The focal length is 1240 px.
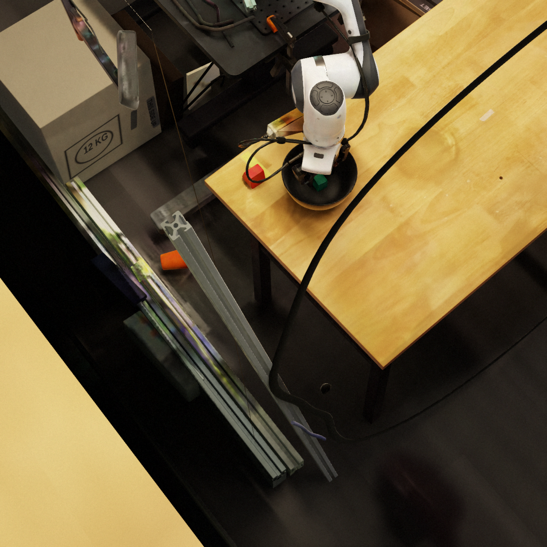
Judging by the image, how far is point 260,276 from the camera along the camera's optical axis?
3337mm

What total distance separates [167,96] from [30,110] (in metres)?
0.452

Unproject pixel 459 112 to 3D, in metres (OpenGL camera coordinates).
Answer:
(0.440, 0.381, -2.937)

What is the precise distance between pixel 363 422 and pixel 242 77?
3.580 feet

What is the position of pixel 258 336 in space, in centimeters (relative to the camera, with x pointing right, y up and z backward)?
(-4.3, -17.6, -349.6)

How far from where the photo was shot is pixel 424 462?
3.346 m

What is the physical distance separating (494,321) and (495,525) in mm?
581

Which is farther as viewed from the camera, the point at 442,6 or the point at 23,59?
the point at 23,59

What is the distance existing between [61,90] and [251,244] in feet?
2.251

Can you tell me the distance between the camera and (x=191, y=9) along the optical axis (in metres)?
3.098

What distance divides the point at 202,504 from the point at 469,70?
1283 mm

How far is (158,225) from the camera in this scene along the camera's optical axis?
11.588 ft

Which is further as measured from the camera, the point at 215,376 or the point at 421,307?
the point at 215,376

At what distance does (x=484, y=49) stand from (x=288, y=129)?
63.8 centimetres

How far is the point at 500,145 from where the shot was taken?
2.900 meters

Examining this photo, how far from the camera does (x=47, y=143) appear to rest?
3406 millimetres

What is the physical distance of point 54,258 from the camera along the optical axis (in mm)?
3597

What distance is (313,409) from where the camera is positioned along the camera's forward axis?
2.566 m

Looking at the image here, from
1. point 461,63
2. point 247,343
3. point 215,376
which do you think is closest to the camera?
point 247,343

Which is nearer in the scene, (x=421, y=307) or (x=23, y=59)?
(x=421, y=307)

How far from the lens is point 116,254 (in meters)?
3.485

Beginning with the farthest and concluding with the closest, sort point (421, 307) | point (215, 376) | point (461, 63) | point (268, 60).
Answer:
1. point (215, 376)
2. point (268, 60)
3. point (461, 63)
4. point (421, 307)

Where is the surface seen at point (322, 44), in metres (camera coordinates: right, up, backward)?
(0.150, 0.694, -3.768)
